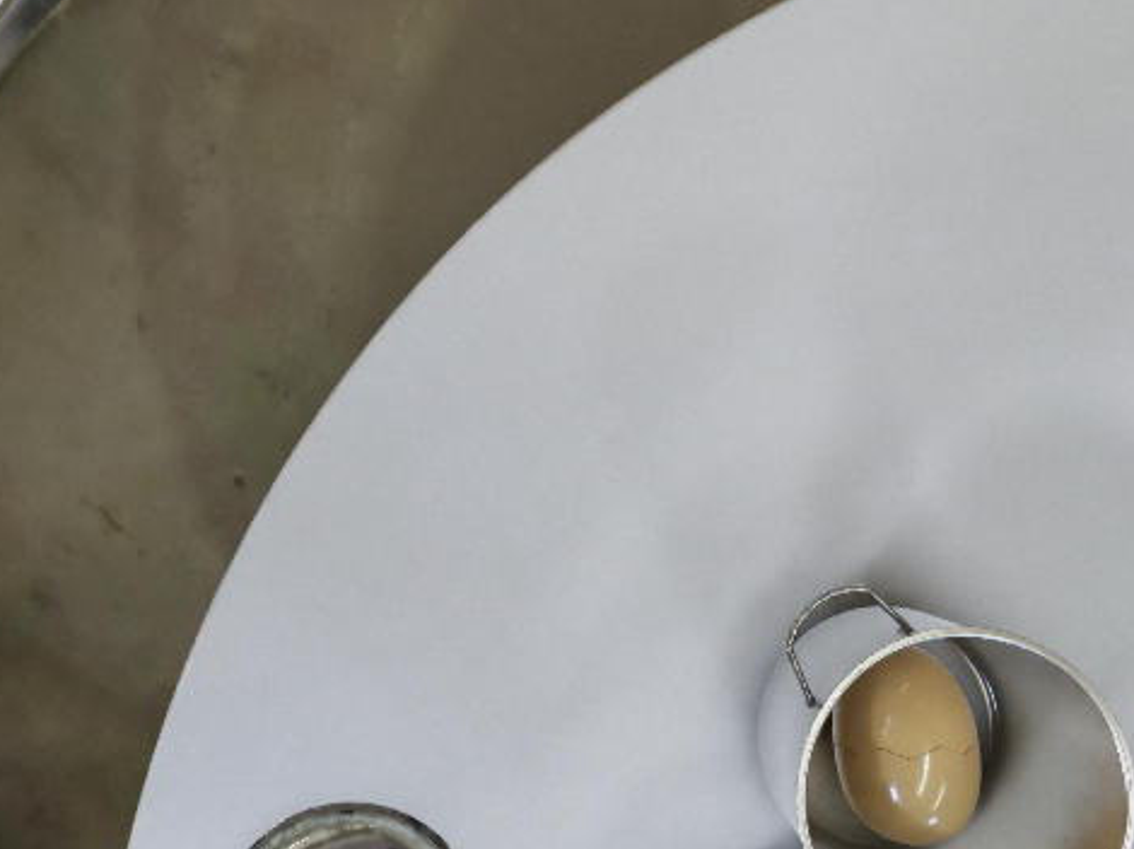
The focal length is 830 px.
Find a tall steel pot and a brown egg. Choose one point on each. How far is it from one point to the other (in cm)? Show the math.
Tall steel pot: at (1038, 794), depth ≈ 27.1 cm
Brown egg: at (901, 811), depth ≈ 25.4 cm
Offset in the image plane ≈ 5.1 cm
Depth offset = 27.1 - 25.4 = 1.7 cm
Straight-line distance = √(offset in the image plane² + depth offset²) = √(5.1² + 1.7²) = 5.4 cm
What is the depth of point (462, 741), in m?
0.296
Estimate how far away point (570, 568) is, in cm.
29.9
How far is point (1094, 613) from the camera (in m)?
0.302
